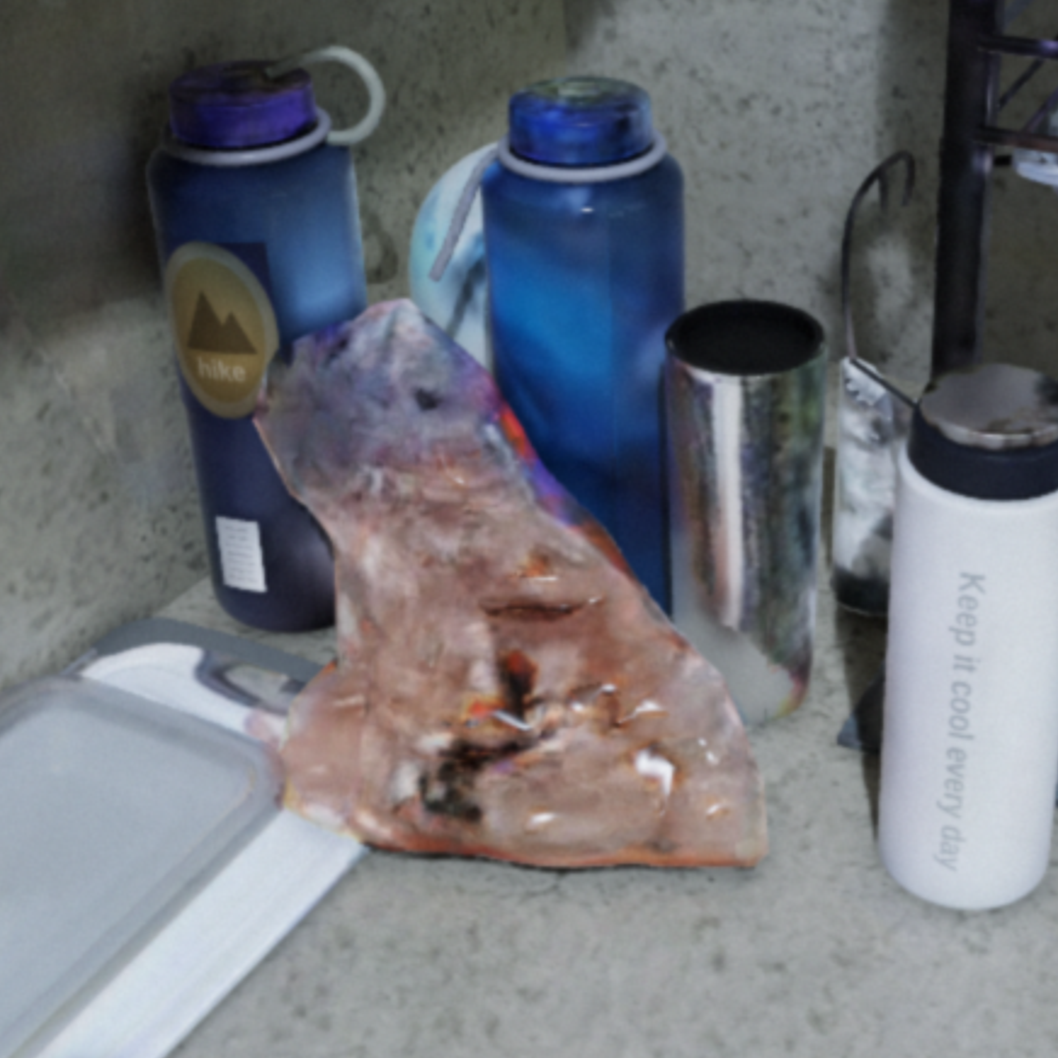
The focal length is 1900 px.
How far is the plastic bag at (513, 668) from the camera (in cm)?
86.4
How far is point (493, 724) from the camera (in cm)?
80.3
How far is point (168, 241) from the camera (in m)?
0.86
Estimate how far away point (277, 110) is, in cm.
84.2
